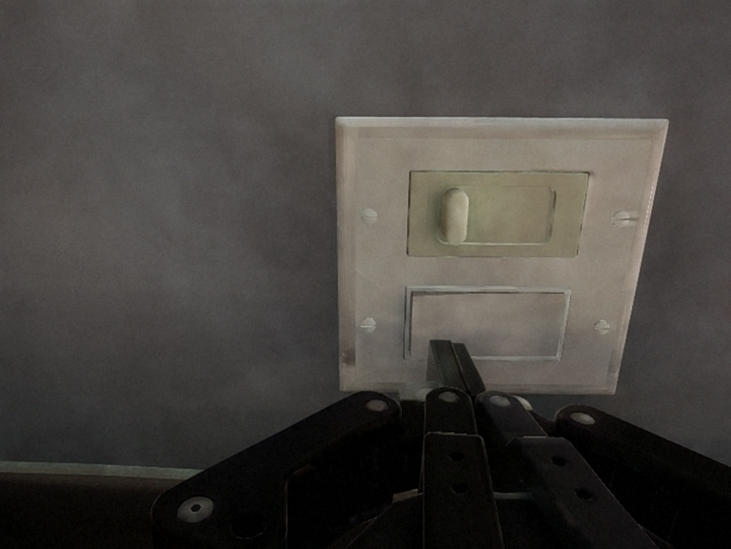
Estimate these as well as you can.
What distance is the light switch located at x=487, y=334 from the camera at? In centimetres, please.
20.8 centimetres.

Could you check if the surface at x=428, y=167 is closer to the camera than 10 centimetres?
No.

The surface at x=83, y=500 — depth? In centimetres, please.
24.2 centimetres.

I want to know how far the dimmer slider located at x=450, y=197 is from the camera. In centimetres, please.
18.3 centimetres.

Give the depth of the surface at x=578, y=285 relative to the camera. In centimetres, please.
20.2 centimetres.

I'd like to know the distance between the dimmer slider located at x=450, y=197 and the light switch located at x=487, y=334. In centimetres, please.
6.2 centimetres.

